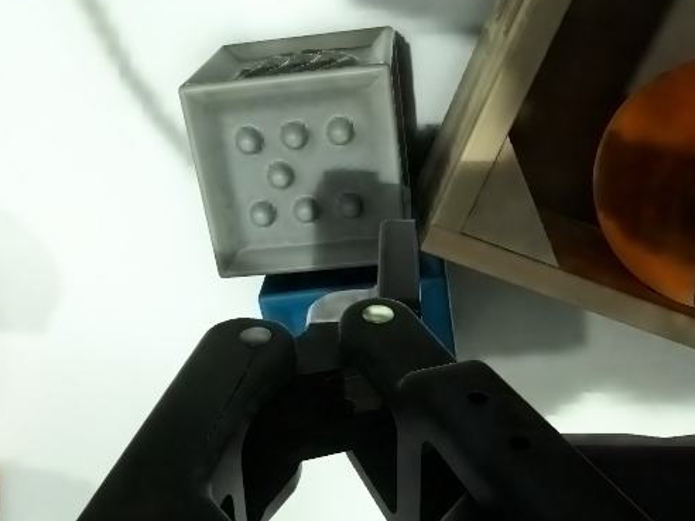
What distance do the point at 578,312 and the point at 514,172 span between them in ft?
0.311

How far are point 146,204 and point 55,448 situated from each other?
0.118 metres

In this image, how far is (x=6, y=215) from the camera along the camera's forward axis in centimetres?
28.0

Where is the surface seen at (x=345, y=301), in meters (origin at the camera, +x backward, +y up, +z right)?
(-0.138, -0.007, 0.000)

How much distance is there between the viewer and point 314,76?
19.7 centimetres

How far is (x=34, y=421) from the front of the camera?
319mm

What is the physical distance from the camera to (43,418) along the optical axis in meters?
0.319

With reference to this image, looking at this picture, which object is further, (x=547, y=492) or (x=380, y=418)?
(x=380, y=418)

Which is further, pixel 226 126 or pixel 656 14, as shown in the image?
pixel 656 14

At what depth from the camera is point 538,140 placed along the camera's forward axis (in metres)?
0.251

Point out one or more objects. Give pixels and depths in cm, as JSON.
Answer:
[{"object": "gray block", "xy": [259, 137], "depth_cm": 20.9}]

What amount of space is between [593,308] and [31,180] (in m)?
0.188

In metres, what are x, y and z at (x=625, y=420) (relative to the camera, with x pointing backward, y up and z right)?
(-0.303, -0.060, 0.105)

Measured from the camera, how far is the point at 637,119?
0.205 m

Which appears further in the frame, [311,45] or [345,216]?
[311,45]

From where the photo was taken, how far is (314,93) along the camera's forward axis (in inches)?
7.98

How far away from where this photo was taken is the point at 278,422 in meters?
0.119

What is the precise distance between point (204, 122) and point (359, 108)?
0.040 metres
